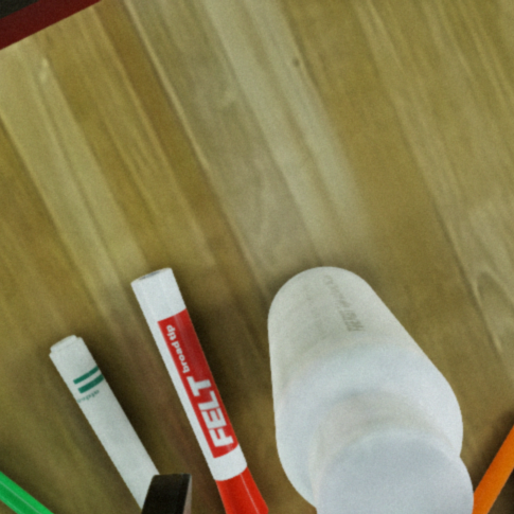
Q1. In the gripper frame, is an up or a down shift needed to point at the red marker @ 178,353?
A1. down

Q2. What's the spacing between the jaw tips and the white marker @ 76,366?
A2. approximately 0.197 metres

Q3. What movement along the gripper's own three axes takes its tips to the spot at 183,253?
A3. left 0.063 metres, then up 0.023 metres, then forward 0.181 metres

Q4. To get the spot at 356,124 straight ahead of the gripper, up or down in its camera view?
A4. up

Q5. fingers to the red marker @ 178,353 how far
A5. approximately 0.175 metres

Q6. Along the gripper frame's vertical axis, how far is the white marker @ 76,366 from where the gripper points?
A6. down 0.022 metres

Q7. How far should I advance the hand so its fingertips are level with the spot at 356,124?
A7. approximately 0.183 metres

